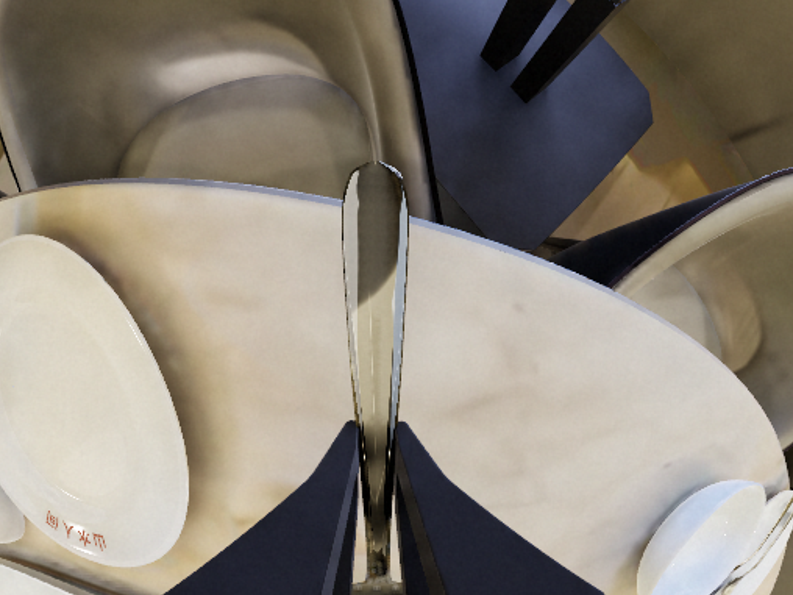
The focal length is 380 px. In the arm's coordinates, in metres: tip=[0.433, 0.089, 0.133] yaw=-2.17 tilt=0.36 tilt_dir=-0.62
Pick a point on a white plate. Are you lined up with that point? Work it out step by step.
White plate: at (42, 370)
Where the gripper would land: (373, 375)
Offset right in the picture ≈ -0.195 m
Offset up in the picture ≈ -0.018 m
Picture right, in the arm's axes = (cos(yaw), sin(yaw)) = (cos(-2.17), sin(-2.17)) = (-0.564, -0.826)
Picture up, in the arm's axes = (-sin(yaw), cos(yaw)) = (0.826, -0.564)
Move = offset right × picture right + offset up × picture up = -0.195 × (-0.564, -0.826) + (-0.018) × (0.826, -0.564) = (0.095, 0.171) m
Goal = tip + move = (0.433, 0.089) + (0.095, 0.171) = (0.528, 0.260) m
Distance to move = √(0.095² + 0.171²) = 0.196 m
Lined up (within 0.02 m)? 0.196 ≥ 0.02, so no
